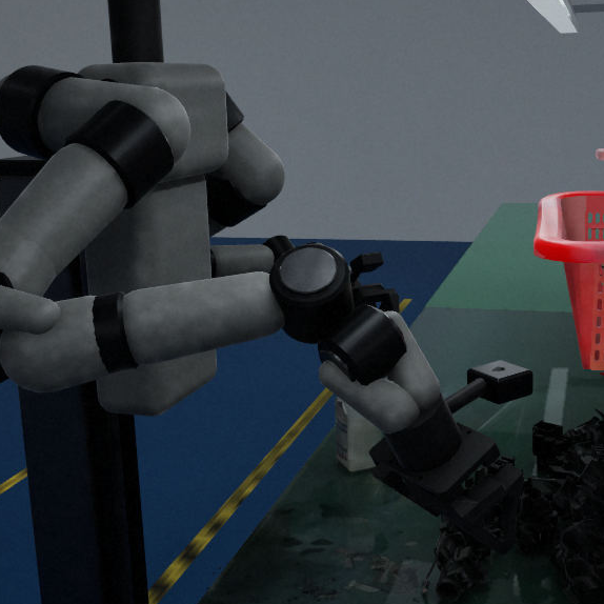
Tell me how much more distant the black moulding at pixel 456,574 is than the spot at 584,362.
(A) 21.5 centimeters
(B) 10.6 centimeters
(C) 43.7 centimeters
(D) 5.2 centimeters
=> A
Let me know the depth of the spot at 349,320.
(A) 73.5 centimeters
(B) 41.0 centimeters
=> A
Which object, the spot at 339,430 or the spot at 62,316, has more distance to the camera?
(A) the spot at 339,430
(B) the spot at 62,316
=> A
